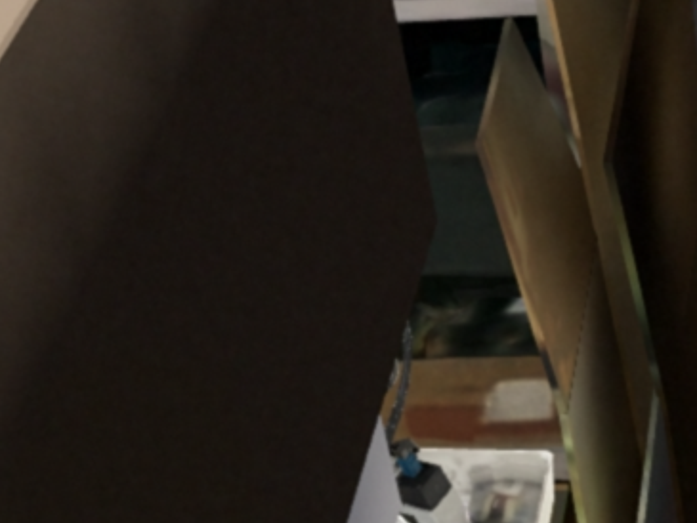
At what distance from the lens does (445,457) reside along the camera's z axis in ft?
6.114

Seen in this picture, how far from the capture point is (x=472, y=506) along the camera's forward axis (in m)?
1.843

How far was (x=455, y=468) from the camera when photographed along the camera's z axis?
1.868m

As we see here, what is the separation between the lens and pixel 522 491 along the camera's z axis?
184.0 cm

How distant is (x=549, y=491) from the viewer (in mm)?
1818

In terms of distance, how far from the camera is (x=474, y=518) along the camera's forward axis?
182.7 centimetres
